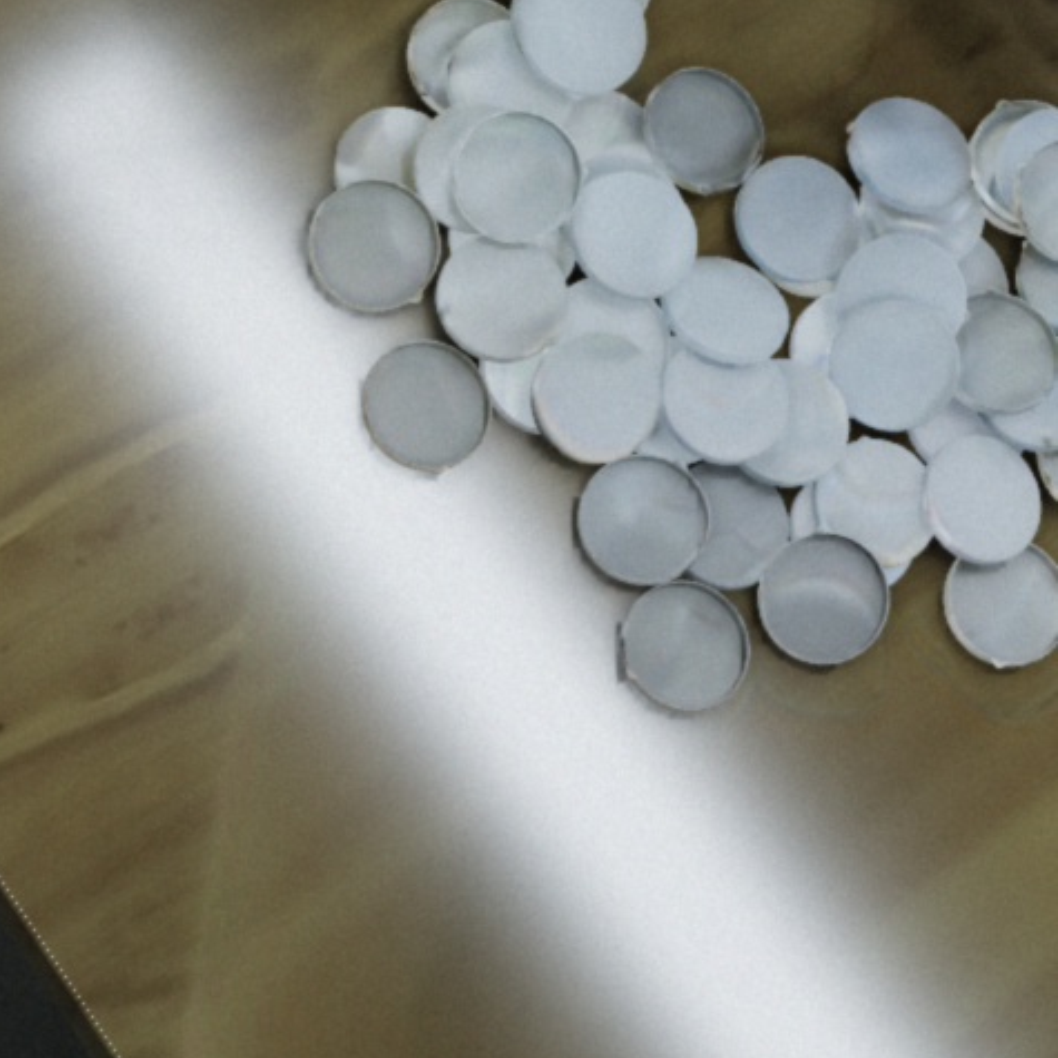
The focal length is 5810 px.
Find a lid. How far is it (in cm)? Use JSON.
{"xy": [638, 495], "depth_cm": 239.7}
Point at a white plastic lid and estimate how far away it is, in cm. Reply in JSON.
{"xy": [892, 161], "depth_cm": 245.3}
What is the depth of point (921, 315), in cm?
242.2
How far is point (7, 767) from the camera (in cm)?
230.7
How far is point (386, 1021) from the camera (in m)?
2.322
